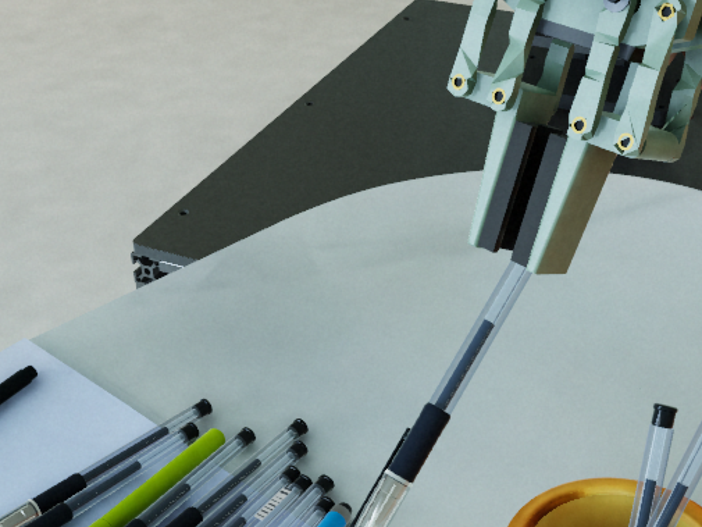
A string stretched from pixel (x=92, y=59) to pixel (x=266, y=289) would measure 1.6 m.
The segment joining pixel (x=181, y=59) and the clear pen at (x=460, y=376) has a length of 1.9 m.
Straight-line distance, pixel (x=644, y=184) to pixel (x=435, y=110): 0.4 m.
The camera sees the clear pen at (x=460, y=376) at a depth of 0.5 m.
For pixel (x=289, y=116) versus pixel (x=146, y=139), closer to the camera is pixel (x=289, y=116).
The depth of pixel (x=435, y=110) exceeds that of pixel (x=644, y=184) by 0.3 m.
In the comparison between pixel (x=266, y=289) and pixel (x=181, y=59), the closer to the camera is pixel (x=266, y=289).
